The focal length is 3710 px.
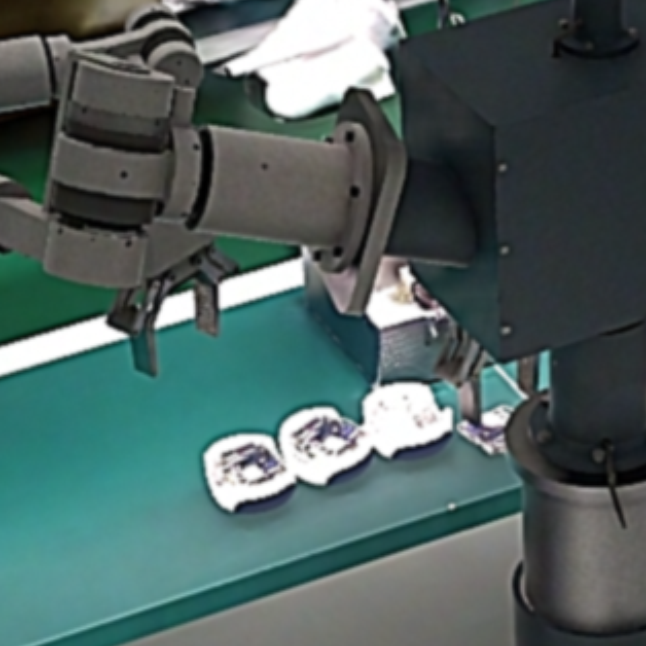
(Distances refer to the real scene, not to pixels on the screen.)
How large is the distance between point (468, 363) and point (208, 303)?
0.807ft

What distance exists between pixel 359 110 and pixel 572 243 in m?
0.20

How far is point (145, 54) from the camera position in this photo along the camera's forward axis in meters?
3.12

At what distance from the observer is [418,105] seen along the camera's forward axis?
2.91 meters

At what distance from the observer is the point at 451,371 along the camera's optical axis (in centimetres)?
340.8

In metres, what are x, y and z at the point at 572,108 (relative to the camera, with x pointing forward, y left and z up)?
(2.814, -0.190, 0.163)

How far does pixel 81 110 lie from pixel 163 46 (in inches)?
12.87

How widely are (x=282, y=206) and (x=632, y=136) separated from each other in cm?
27.6

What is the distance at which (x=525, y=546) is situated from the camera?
10.324 feet

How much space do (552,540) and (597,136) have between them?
1.367 ft

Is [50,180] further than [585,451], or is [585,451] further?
[585,451]

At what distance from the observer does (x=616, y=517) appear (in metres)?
3.07

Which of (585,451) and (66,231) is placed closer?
(66,231)

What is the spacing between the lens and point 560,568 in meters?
3.11

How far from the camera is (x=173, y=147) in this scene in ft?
9.22

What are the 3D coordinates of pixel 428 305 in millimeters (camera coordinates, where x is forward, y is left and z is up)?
(3532, -101, 17)

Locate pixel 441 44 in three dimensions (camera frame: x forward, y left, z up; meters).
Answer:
(2.902, -0.092, 0.218)

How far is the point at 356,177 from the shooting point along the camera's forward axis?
2838 millimetres

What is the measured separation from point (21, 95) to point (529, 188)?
0.49 meters

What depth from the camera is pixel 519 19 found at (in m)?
2.93
